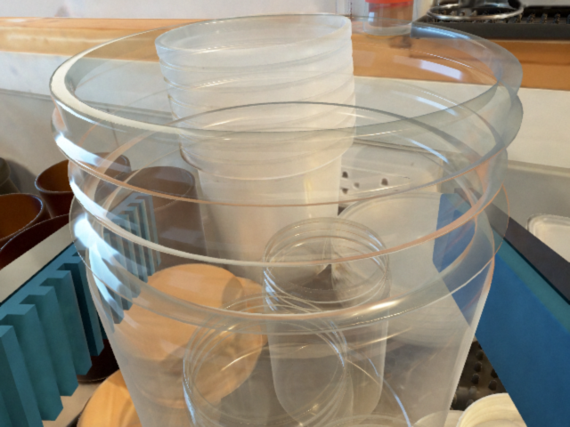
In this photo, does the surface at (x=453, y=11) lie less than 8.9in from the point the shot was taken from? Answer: No.
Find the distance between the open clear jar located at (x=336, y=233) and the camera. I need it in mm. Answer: 37mm.
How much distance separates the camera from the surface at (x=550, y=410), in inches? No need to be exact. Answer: 2in.
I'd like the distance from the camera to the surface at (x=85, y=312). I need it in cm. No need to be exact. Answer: 6cm.
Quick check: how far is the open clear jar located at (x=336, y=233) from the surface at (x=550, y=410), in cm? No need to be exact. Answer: 3cm.
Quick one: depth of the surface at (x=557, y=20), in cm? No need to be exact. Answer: 29cm.
